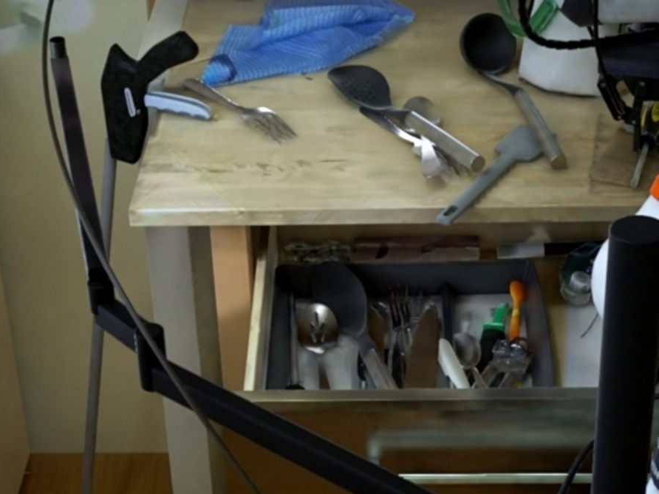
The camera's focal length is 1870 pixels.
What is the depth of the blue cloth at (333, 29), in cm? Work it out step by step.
Real span ~ 28.8 cm
Edges: (217, 48), (413, 17)
Span in pixels = sqrt((413 - 217)**2 + (48 - 17)**2) = 198 px
Distance from the camera = focal length * real span / span in pixels = 1870 * 28.8 / 198 = 272.0 cm
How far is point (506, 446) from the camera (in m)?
2.01
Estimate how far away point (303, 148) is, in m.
2.37
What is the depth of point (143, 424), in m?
3.31
